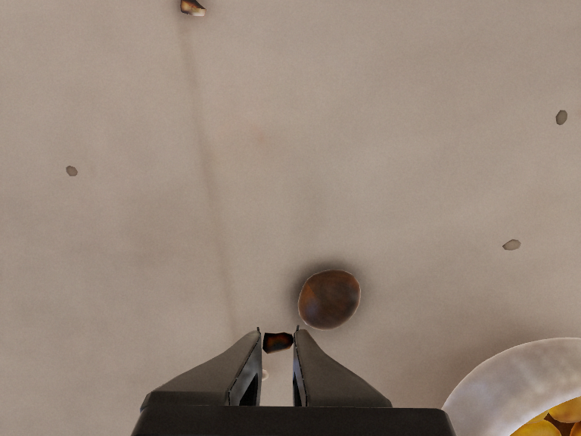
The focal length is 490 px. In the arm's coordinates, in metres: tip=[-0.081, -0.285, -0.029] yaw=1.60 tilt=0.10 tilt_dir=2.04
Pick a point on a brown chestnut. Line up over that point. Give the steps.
Brown chestnut: pixel (334, 292)
Spot straight below the gripper: (272, 297)
Offset right in the picture: about 0.025 m
Offset up in the picture: about 0.010 m
Picture right, in the arm's axes = (cos(yaw), sin(yaw)) = (cos(1.60), sin(1.60)) = (-0.029, 1.000)
Picture up, in the arm's axes = (-sin(yaw), cos(yaw)) = (-1.000, -0.029)
Move = offset right * picture right + offset up * picture up = 0.025 * (-0.029, 1.000) + 0.010 * (-1.000, -0.029) = (-0.011, 0.025) m
New position = tip + move = (-0.081, -0.285) + (-0.011, 0.025) = (-0.092, -0.260) m
Length of the move = sqrt((-0.011)^2 + 0.025^2) = 0.027 m
Lined up before moving (within 0.02 m)? 0.027 >= 0.02, so no
